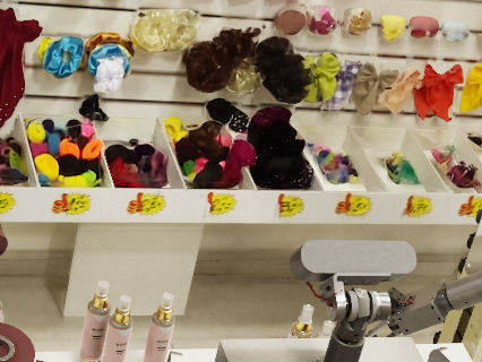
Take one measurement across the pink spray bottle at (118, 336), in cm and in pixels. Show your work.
Physical size ≈ 4.2 cm
Endpoints: (106, 334), (130, 339)
Size in the image = √((130 − 106)² + (339 − 334)²) = 25 px
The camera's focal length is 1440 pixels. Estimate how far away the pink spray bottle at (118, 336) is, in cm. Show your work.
Distance = focal length × physical size ÷ size in the image = 1440 × 4.2 ÷ 25 = 241.9 cm
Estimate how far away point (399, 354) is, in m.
1.913
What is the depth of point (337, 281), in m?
1.785
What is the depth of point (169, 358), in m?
1.853
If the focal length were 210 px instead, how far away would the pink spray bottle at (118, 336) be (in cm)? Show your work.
Distance = focal length × physical size ÷ size in the image = 210 × 4.2 ÷ 25 = 35.3 cm
